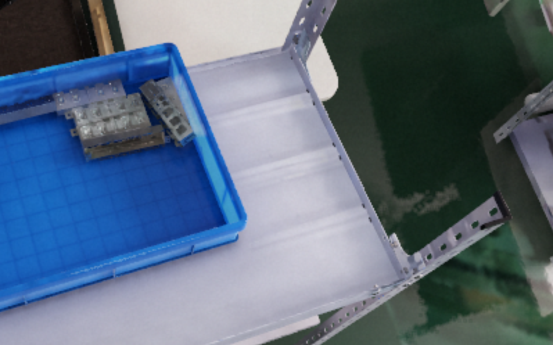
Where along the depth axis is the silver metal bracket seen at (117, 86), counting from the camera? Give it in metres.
1.28
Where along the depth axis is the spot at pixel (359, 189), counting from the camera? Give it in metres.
1.27
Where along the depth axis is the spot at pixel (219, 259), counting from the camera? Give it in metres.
1.19
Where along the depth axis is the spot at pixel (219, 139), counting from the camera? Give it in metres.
1.29
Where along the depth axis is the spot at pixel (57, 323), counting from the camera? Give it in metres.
1.10
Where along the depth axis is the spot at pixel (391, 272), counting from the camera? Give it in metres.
1.22
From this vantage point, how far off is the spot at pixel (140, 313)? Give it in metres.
1.12
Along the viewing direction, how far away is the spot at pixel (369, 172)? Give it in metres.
2.43
